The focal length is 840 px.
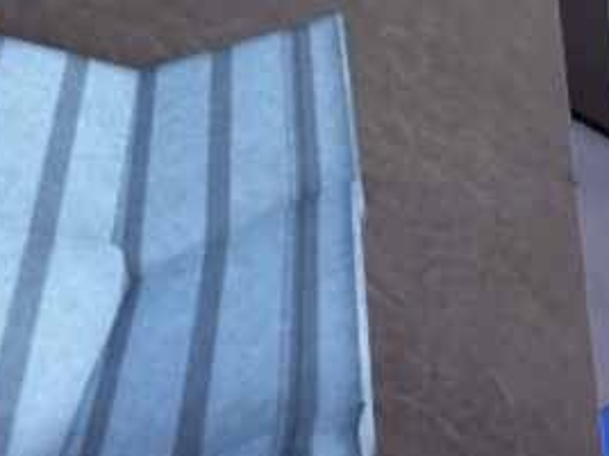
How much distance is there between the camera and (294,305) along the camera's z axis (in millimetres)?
192

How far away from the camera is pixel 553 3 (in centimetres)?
43.1

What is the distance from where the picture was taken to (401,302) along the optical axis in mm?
279

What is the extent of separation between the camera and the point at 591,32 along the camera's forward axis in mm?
1892

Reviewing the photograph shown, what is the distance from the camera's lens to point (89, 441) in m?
0.19

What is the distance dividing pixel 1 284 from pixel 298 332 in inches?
3.29

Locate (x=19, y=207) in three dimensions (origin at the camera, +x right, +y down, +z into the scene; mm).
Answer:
(-79, -6, 236)

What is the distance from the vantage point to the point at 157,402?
0.19 meters

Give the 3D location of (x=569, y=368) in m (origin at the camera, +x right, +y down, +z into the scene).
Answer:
(0.092, 0.049, 0.291)

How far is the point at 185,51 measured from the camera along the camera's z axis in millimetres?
306

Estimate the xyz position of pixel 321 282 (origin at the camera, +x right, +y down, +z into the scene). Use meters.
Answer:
(0.004, 0.012, 0.194)

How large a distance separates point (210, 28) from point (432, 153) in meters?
0.10

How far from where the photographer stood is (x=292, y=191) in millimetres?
229

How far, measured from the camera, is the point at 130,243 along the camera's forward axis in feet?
0.78
